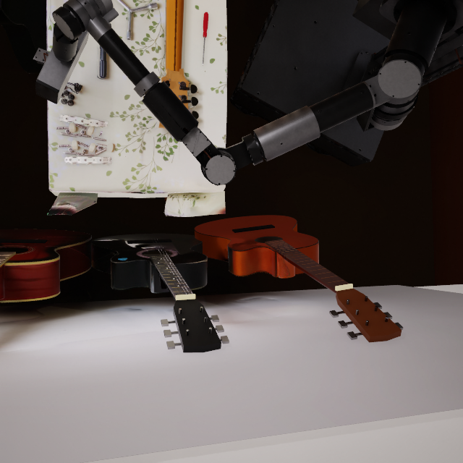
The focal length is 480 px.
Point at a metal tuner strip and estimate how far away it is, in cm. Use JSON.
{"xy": [73, 119], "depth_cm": 113.6}
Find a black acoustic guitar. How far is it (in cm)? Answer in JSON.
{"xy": [129, 253], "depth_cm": 150.0}
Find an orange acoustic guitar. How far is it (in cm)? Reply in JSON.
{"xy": [274, 241], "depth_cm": 152.7}
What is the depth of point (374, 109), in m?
0.964
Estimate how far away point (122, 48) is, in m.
0.809
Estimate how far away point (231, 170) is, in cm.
88.7
